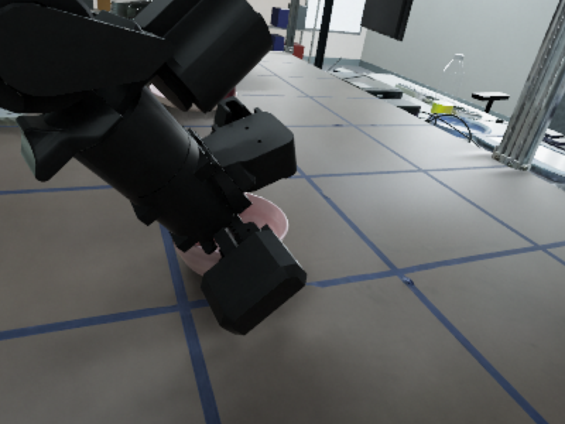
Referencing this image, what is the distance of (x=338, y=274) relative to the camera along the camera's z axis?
44.2 cm

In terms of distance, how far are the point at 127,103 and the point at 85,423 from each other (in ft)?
0.695

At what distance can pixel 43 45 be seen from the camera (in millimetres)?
155

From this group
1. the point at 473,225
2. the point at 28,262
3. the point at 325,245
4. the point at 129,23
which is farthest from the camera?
the point at 473,225

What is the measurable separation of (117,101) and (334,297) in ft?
0.935

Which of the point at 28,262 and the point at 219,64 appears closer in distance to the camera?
the point at 219,64

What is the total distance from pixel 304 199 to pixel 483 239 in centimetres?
25.0

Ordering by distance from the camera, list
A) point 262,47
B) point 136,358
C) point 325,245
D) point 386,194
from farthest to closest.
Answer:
1. point 386,194
2. point 325,245
3. point 136,358
4. point 262,47

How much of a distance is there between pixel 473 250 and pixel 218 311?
0.397 meters

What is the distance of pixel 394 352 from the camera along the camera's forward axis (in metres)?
0.358

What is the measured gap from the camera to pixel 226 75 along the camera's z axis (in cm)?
22.8

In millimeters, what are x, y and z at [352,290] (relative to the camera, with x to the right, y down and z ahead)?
(73, 81, 423)

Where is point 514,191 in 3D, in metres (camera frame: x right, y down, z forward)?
(0.409, -0.037, 0.715)

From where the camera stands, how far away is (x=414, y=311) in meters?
0.408

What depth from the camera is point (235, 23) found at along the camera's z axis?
218 millimetres

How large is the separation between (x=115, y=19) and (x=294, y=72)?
1.255 metres

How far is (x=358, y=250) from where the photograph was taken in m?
0.487

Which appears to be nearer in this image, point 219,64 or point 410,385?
point 219,64

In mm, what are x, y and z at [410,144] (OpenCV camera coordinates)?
(275, -145, 864)

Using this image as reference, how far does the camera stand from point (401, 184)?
2.218 feet

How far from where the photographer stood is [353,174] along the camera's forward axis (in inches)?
26.96

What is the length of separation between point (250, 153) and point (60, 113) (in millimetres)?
115
